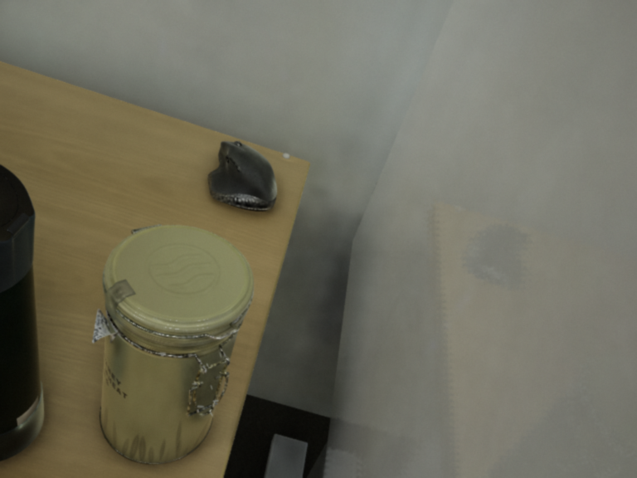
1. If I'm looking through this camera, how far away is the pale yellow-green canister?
346 mm.
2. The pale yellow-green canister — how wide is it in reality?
86 mm.
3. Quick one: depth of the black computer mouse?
681 mm.
